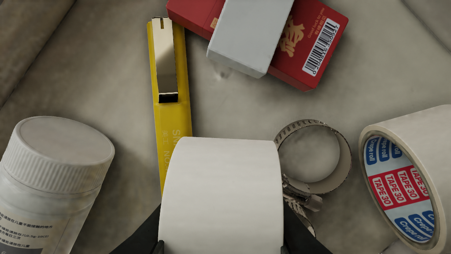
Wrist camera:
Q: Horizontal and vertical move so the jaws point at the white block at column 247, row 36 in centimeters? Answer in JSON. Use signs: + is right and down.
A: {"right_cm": 0.9, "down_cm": -5.4}
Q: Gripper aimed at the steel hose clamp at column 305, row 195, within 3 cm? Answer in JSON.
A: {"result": false}
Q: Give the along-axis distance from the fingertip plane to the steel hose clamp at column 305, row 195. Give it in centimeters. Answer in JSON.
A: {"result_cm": 1.8}
